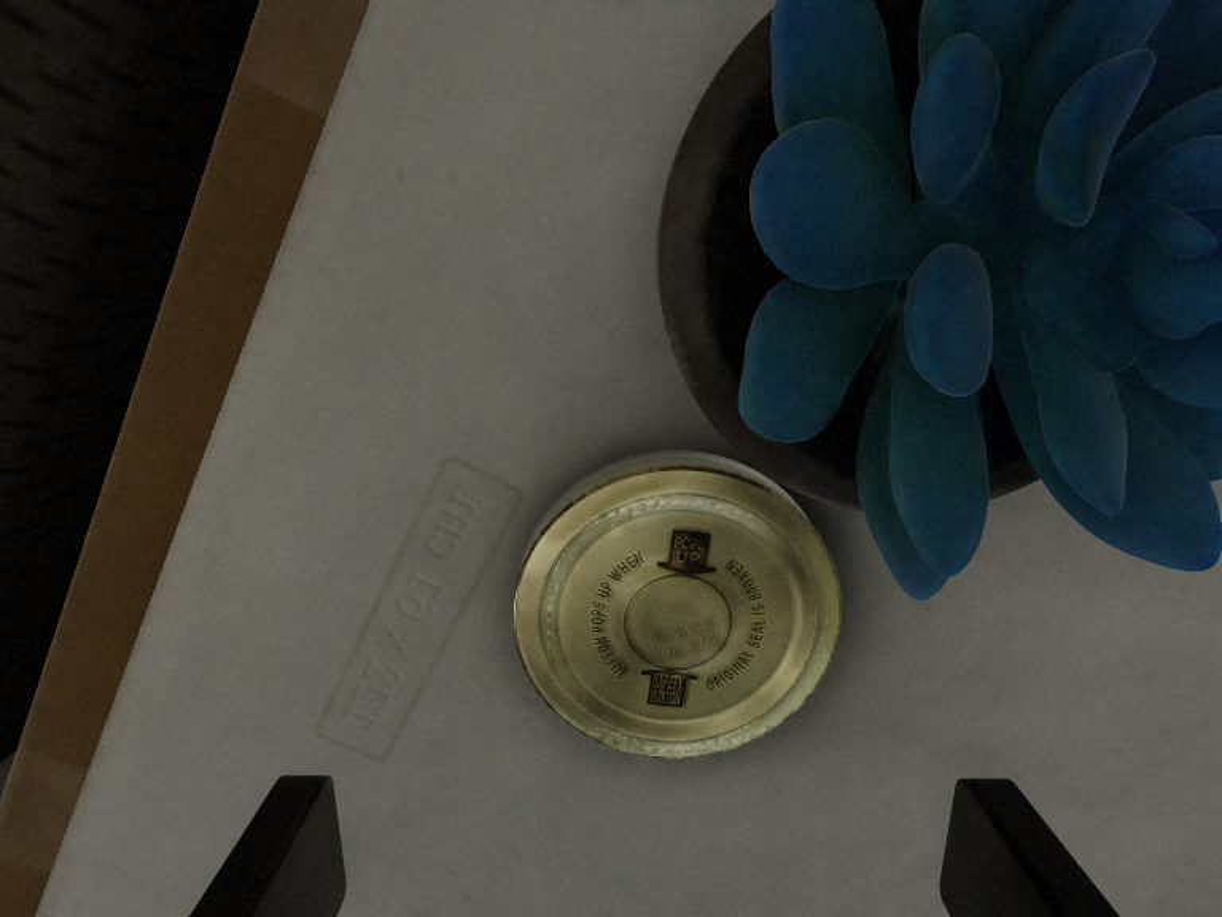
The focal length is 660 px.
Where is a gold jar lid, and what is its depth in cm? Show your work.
Pixel: (683, 659)
Opposite edges: (512, 604), (841, 604)
Size in the image = 841 - 512 = 329 px
True size ≈ 6.5 cm
Distance = focal length × true size / size in the image = 660 × 6.5 / 329 = 13.0 cm
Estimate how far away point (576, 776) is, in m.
0.15
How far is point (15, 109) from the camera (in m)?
0.17
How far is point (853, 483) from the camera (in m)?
0.08
